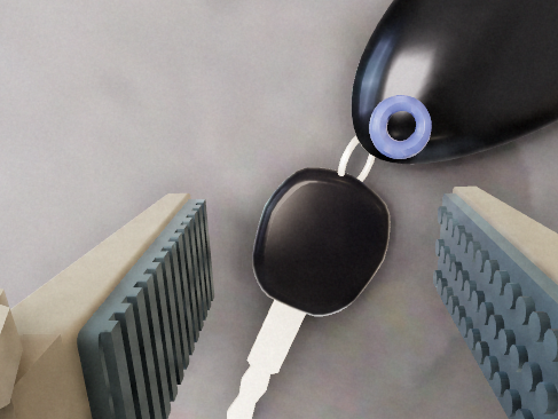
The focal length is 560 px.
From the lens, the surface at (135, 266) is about 7 centimeters away.
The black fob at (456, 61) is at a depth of 11 centimeters.
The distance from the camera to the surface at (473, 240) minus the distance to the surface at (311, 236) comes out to -4 centimeters.
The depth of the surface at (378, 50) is 11 centimeters.
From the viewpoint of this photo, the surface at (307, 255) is 12 centimeters away.
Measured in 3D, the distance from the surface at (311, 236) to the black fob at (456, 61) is 4 centimeters.
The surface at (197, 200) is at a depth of 10 centimeters.
